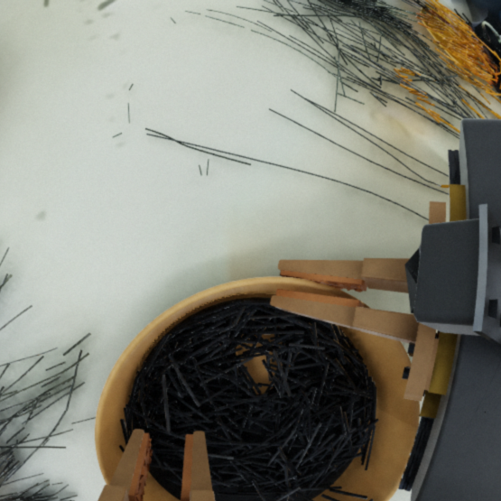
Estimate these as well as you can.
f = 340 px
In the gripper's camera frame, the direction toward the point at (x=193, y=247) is up.
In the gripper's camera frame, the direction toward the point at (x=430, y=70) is up.
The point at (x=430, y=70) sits 7.3 inches from the camera.
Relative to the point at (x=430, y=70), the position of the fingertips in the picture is lower.
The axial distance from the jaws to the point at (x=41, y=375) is 2.0 inches.
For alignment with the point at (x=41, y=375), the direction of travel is left.
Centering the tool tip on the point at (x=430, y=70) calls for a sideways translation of 7.1 inches right.
